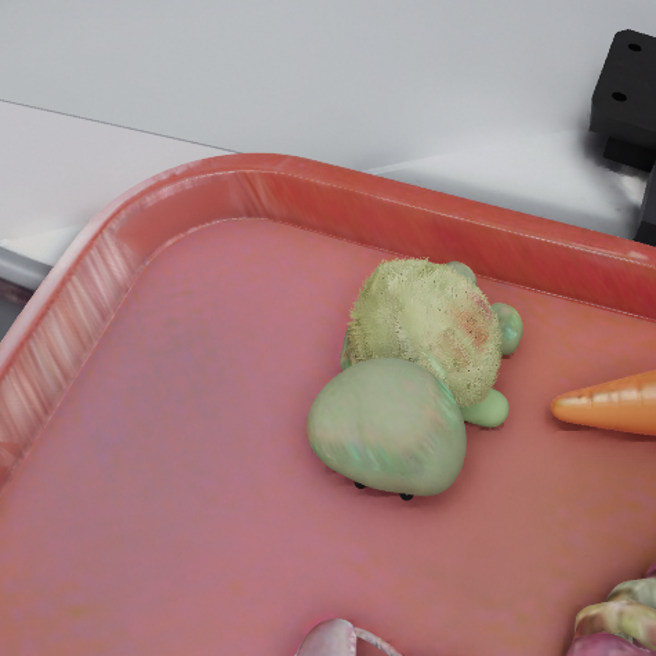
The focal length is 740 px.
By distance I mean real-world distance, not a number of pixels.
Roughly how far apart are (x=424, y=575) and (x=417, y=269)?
0.077m

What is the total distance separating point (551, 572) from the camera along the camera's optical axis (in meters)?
0.172

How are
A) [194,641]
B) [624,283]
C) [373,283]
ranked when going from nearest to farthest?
[194,641], [373,283], [624,283]

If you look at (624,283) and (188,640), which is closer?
(188,640)

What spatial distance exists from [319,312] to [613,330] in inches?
3.54

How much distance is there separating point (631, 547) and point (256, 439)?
10.3 cm

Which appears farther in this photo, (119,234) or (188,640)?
(119,234)

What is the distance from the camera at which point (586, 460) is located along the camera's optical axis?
0.622 feet

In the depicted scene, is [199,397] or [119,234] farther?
[119,234]

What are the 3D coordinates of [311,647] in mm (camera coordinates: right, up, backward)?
(-6, -72, -156)

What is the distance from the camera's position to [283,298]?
0.737 ft

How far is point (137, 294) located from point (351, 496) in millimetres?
93

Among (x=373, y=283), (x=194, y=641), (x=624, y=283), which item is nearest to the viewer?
(x=194, y=641)

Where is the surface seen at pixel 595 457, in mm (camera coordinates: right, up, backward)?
(72, -37, -190)

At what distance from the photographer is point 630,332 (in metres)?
0.213

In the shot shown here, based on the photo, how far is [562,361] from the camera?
0.683 feet

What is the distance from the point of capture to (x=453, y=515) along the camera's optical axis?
0.601 feet

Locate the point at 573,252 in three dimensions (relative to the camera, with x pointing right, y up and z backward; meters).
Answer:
(0.075, 0.023, -0.215)

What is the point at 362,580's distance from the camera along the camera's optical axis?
0.572ft

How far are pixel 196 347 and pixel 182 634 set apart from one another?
0.084 meters

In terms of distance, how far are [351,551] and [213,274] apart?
0.322 ft

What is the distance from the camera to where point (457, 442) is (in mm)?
169

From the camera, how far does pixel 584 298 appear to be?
22.0 cm
